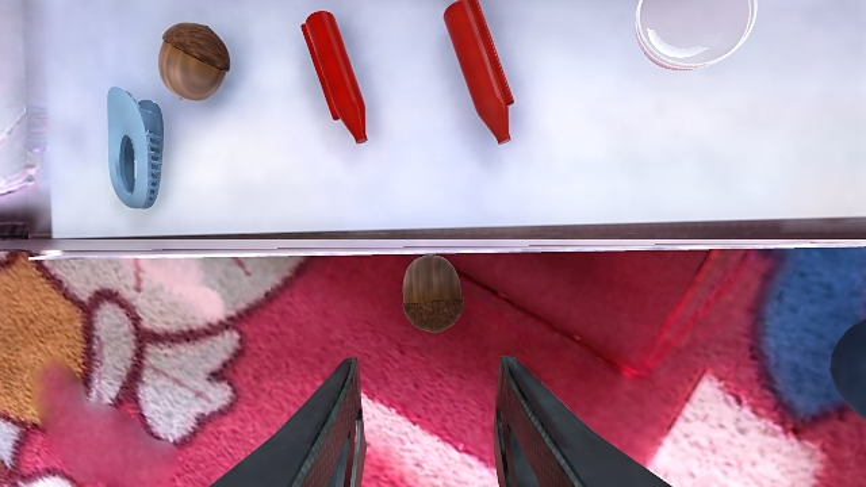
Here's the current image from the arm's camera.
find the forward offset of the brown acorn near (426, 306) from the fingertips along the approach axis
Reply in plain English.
Roughly 0.015 m.
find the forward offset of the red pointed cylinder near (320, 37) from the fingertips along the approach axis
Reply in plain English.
Roughly 0.058 m.
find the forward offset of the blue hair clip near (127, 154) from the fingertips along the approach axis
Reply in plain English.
Roughly 0.059 m.
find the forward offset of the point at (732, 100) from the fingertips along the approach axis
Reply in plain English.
Roughly 0.043 m.
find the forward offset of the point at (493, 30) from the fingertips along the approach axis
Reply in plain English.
Roughly 0.062 m.
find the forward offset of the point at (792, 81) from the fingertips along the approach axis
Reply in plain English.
Roughly 0.043 m.
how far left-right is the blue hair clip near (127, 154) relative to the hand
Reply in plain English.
0.098 m left, roughly.
